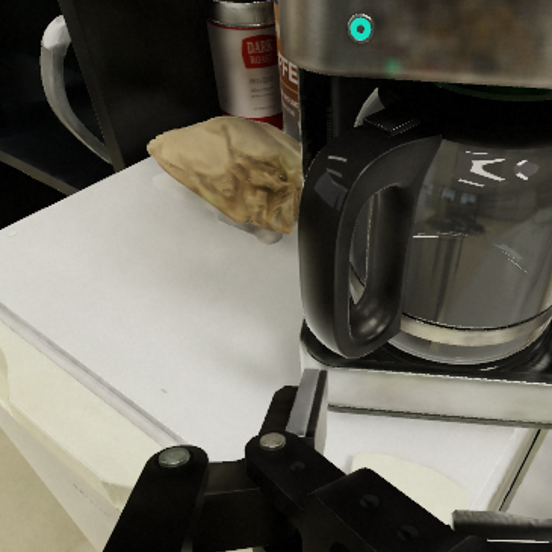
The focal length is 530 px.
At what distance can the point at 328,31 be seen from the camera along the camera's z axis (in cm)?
20.0

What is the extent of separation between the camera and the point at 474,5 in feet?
0.60

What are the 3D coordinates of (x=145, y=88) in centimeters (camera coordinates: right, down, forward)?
(-13.2, -20.1, 62.4)

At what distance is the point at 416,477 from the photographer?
11.99 inches

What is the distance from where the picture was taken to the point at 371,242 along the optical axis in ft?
0.94

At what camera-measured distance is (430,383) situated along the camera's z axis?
0.32 meters

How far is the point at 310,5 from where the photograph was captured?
0.20m

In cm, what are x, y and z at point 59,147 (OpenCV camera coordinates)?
(-33.3, -20.3, 94.3)

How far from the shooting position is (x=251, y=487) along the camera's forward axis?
103 mm

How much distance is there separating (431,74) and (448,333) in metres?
0.15

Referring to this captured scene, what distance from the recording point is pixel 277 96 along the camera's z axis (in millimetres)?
645
